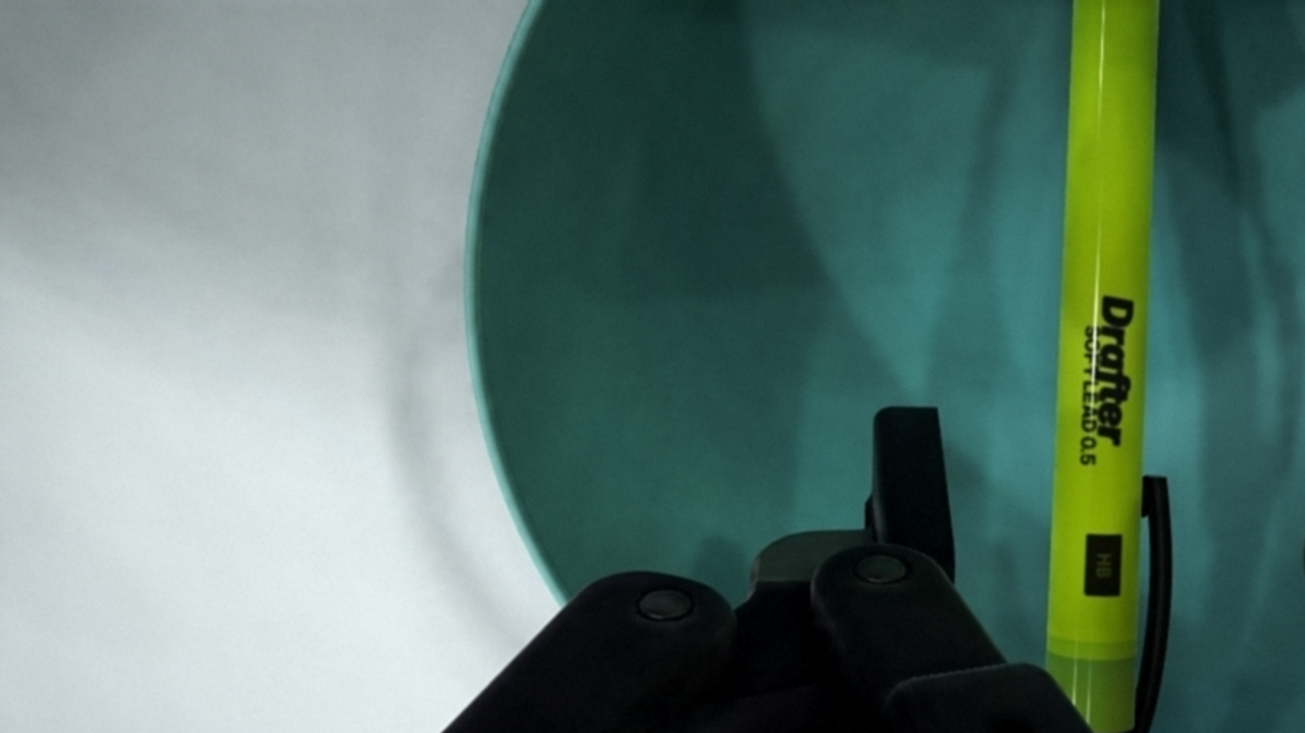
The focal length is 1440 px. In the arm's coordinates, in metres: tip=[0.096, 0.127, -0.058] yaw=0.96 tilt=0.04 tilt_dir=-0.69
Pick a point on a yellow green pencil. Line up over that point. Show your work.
Yellow green pencil: at (1114, 394)
Spot straight below the gripper: (1085, 372)
Gap right in the image ~ 0.004 m
Gap up in the image ~ -0.002 m
Image right, in the arm's axes = (cos(yaw), sin(yaw)) = (cos(0.96), sin(0.96)) = (0.574, 0.819)
Image up, in the arm's axes = (-sin(yaw), cos(yaw)) = (-0.819, 0.574)
Move = gap right * image right + gap up * image up = 0.004 * (0.574, 0.819) + (-0.002) * (-0.819, 0.574) = (0.004, 0.002) m
New position = tip + move = (0.096, 0.127) + (0.004, 0.002) = (0.100, 0.129) m
Distance to move = sqrt(0.004**2 + 0.002**2) = 0.004 m
Already lined up (within 0.02 m)? 0.004 < 0.02, so yes
